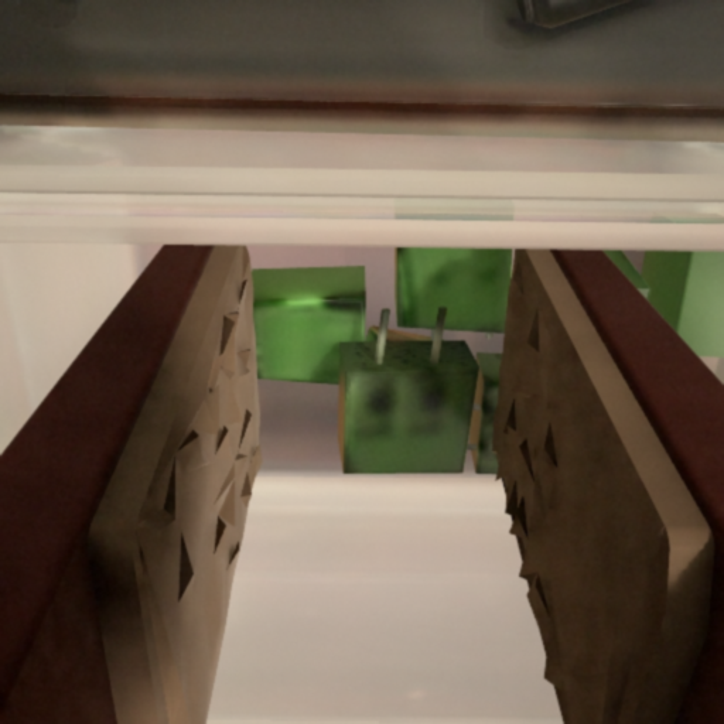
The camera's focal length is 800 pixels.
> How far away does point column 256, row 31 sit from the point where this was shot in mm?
75
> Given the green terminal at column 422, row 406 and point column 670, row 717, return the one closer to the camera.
point column 670, row 717
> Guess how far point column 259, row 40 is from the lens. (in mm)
75
